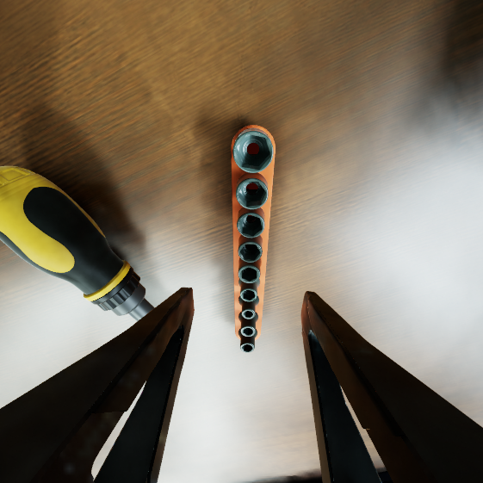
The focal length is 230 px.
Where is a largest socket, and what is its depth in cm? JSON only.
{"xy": [258, 158], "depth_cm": 9.7}
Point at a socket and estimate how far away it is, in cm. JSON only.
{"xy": [244, 195], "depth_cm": 10.2}
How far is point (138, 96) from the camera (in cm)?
9.9
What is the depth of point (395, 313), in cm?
14.7
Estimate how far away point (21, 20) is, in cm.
8.9
